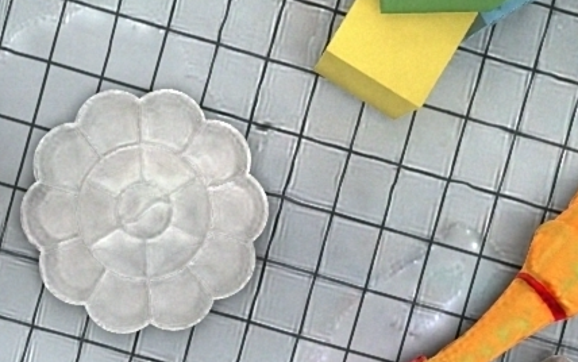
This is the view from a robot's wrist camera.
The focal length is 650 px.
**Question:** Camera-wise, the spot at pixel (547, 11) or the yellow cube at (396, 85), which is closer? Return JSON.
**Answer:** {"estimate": "yellow cube at (396, 85)"}

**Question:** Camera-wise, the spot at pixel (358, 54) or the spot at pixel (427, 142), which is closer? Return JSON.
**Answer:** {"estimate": "spot at pixel (358, 54)"}

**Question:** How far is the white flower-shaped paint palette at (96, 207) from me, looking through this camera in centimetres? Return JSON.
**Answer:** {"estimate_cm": 46.2}

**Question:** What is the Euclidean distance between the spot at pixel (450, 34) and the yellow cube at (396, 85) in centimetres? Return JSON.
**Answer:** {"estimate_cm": 4.7}

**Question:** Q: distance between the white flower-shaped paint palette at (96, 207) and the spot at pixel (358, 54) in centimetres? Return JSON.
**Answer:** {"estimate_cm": 21.3}

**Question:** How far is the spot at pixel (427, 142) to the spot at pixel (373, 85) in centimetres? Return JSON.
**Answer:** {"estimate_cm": 8.4}

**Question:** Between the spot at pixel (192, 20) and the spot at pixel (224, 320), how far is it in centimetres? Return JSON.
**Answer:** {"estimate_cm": 22.2}

